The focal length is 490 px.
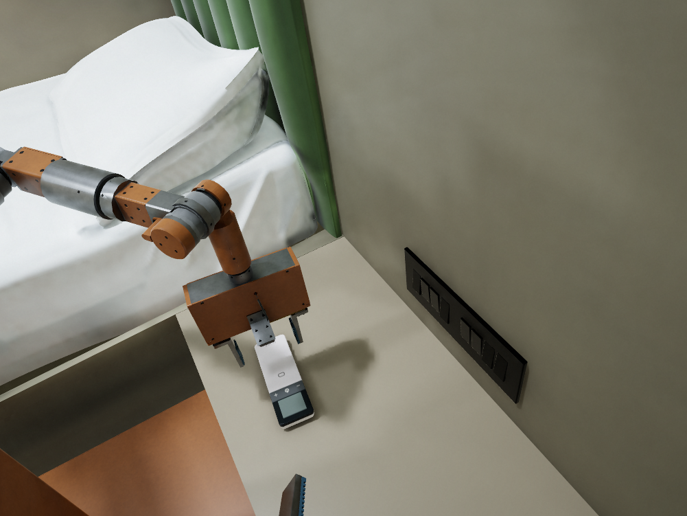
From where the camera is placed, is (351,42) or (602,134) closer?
(602,134)

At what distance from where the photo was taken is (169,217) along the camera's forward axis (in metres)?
0.54

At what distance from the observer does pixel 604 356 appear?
1.578 ft

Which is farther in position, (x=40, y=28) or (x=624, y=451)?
(x=40, y=28)

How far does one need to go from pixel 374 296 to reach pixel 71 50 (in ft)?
3.90

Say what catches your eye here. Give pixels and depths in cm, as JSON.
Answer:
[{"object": "white air conditioner remote", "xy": [289, 378], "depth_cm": 80.4}, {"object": "dark wall panel", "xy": [488, 348], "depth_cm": 67.4}, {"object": "white pillow", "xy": [178, 127], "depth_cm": 86.5}]

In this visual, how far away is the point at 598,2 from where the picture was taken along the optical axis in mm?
334

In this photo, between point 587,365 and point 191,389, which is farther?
point 191,389

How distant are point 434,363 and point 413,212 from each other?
259mm

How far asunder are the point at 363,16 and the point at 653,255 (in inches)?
17.22

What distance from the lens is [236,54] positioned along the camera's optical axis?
97.7cm

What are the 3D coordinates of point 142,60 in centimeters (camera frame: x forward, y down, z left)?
(112.2, -44.3, 45.1)

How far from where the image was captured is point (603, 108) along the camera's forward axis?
365 mm

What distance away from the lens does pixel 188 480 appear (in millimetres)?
827

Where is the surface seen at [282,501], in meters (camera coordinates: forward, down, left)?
(0.392, 0.192, 0.048)

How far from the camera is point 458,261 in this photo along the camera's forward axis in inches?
26.11

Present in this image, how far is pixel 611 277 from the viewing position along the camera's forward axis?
0.43 m

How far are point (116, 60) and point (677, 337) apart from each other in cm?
123.4
